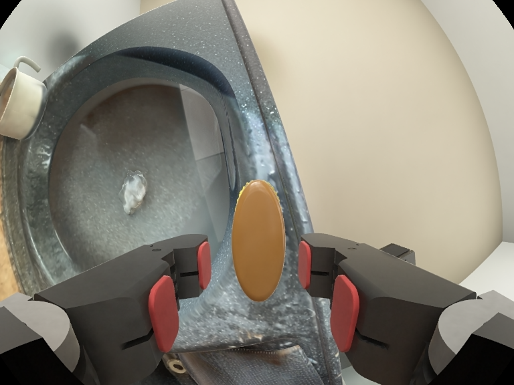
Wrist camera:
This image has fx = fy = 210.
How far should the jaws open to grab the scrub brush?
6 cm
Estimate how far from the lens the cream container is.
23 cm
